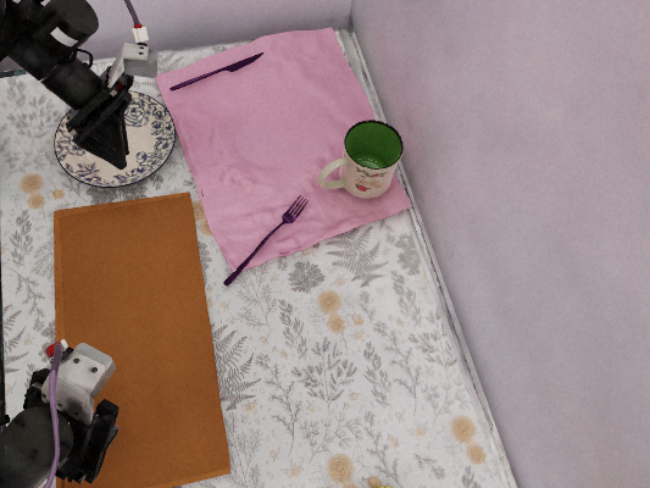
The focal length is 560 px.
Distance (the dark purple fork at x=288, y=220, pixel x=103, y=199) = 334 mm
range to the dark purple fork at x=288, y=220 = 1002 mm
depth to pixel x=54, y=332 = 887 mm
closer to camera (the dark purple knife at x=232, y=67 vs pixel x=470, y=355) = Pixel x=470, y=355
extra depth of the pink cloth placemat at x=238, y=176 over pixel x=328, y=426 = 162 mm
closest to lens, pixel x=153, y=66 or pixel x=103, y=199 = Pixel x=153, y=66
